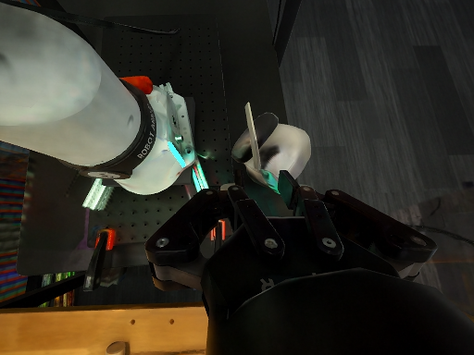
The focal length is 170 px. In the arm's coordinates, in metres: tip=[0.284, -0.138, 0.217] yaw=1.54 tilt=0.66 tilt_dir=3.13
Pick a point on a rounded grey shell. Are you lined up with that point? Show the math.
Rounded grey shell: pixel (265, 153)
Going straight down, the gripper lands at: (244, 199)
Error right in the image ≈ 0.022 m
Error up in the image ≈ 0.055 m
Image right, in the arm's axes = (cos(yaw), sin(yaw)) = (cos(1.54), sin(1.54)) = (0.031, 1.000)
Image up, in the arm's axes = (-sin(yaw), cos(yaw)) = (-1.000, 0.031)
Move = error right × image right + error up × image up = 0.022 × (0.031, 1.000) + 0.055 × (-1.000, 0.031) = (-0.054, 0.024) m
New position = tip + move = (0.284, -0.138) + (-0.054, 0.024) = (0.230, -0.114) m
Distance to move = √((-0.054)² + 0.024²) = 0.059 m
Lined up (within 0.02 m)? 0.059 ≥ 0.02, so no
